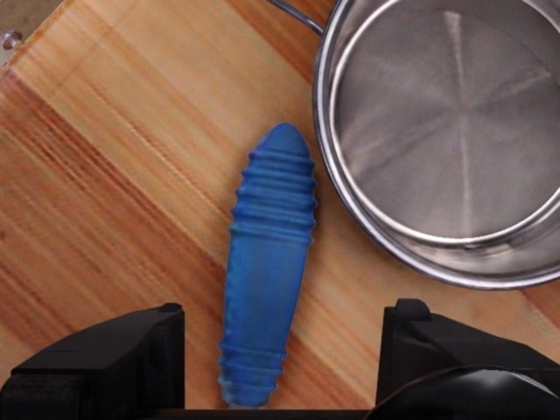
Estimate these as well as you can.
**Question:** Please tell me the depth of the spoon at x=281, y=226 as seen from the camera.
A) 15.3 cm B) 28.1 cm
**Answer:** A

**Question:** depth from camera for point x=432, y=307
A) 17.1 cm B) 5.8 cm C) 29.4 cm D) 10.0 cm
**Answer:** A

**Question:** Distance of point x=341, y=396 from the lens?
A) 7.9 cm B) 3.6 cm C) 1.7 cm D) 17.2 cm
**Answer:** D

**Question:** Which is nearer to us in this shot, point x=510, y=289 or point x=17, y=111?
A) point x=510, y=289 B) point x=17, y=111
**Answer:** A

